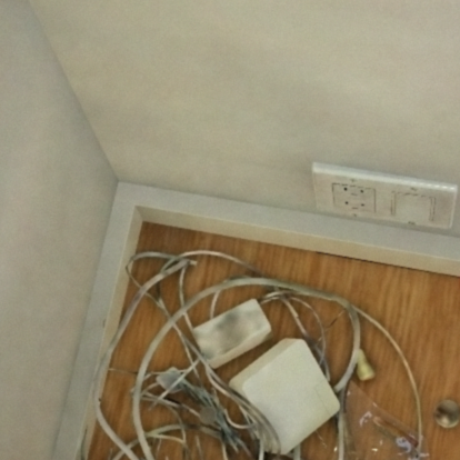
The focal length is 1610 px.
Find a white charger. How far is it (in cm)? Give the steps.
Pixel: (251, 330)
Edges: (201, 349), (265, 317)
Span in pixels = sqrt((265 - 201)^2 + (349 - 317)^2) = 72 px
Actual span ≈ 6.0 cm
Depth = focal length * actual span / span in pixels = 1610 * 6.0 / 72 = 134.2 cm
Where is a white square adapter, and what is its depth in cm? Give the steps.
Pixel: (287, 371)
Edges: (261, 355), (316, 429)
Span in pixels = sqrt((316 - 261)^2 + (429 - 355)^2) = 92 px
Actual span ≈ 7.6 cm
Depth = focal length * actual span / span in pixels = 1610 * 7.6 / 92 = 133.0 cm
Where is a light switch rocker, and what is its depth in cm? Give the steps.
Pixel: (416, 211)
Edges: (395, 206), (429, 211)
Span in pixels = sqrt((429 - 395)^2 + (211 - 206)^2) = 34 px
Actual span ≈ 2.7 cm
Depth = focal length * actual span / span in pixels = 1610 * 2.7 / 34 = 127.9 cm
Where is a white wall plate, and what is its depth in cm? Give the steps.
Pixel: (332, 191)
Edges: (314, 186), (454, 208)
Span in pixels = sqrt((454 - 314)^2 + (208 - 186)^2) = 142 px
Actual span ≈ 10.9 cm
Depth = focal length * actual span / span in pixels = 1610 * 10.9 / 142 = 123.6 cm
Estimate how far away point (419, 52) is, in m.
0.95
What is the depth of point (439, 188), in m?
1.19
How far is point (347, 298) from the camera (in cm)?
138.5
